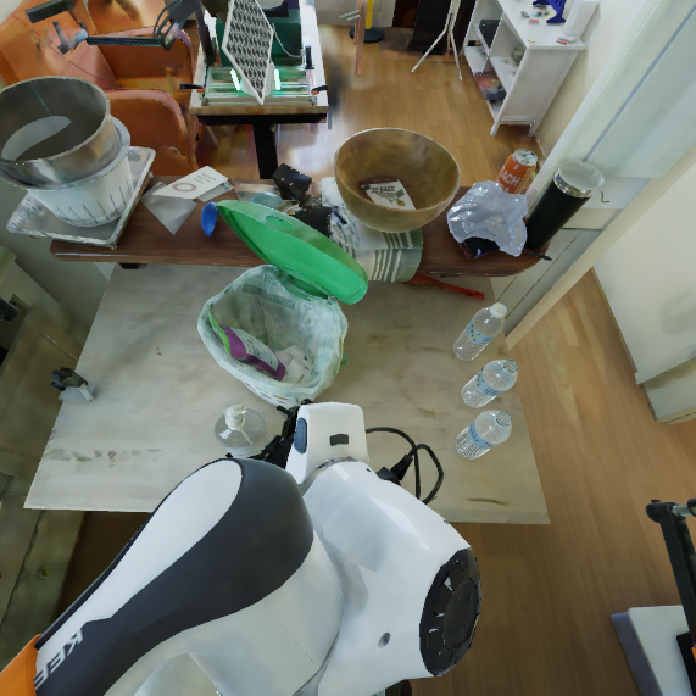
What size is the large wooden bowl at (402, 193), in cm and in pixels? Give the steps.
Actual span: about 27.5 cm
Edge pixels: (336, 180), (460, 180)
Span in the image = 460 - 336 = 124 px
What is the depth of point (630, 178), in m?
0.814
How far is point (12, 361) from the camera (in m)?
1.114
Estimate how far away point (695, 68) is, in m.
0.613
